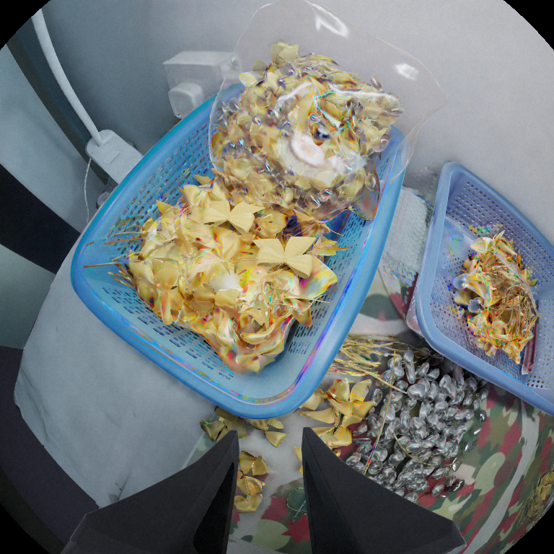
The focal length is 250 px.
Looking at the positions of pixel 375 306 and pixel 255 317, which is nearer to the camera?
pixel 255 317

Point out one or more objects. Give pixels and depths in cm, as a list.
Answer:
- small light blue basket [454, 177]: 20.1 cm

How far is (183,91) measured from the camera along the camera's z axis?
0.209 m

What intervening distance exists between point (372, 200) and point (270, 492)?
25.4 centimetres

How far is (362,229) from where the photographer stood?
17.0 centimetres

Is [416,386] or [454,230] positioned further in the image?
[454,230]

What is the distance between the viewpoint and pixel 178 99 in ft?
0.730

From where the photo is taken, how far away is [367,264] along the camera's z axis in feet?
0.472

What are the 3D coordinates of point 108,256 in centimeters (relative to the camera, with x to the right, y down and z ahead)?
(-15.1, -1.8, 18.5)

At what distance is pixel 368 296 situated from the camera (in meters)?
0.213

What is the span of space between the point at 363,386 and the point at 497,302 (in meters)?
0.154

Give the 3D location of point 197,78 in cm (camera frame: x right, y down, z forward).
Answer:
(-9.1, -22.7, 20.8)

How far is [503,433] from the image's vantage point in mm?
160

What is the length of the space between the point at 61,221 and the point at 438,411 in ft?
2.190

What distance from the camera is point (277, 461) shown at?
6.59 inches

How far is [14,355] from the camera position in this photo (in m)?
0.827

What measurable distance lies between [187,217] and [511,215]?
33.2 cm

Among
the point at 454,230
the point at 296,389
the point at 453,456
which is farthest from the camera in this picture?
the point at 454,230
